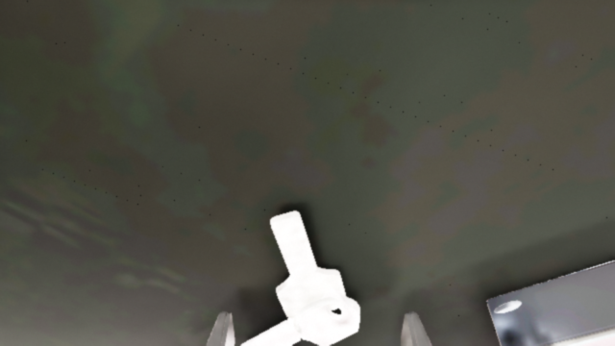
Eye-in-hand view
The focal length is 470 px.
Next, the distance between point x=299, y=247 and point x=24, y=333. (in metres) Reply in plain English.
About 0.098 metres, straight-line.

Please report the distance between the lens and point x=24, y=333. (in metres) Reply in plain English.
0.144 metres.

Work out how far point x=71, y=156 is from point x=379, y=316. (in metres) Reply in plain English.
Roughly 0.094 metres in a straight line.

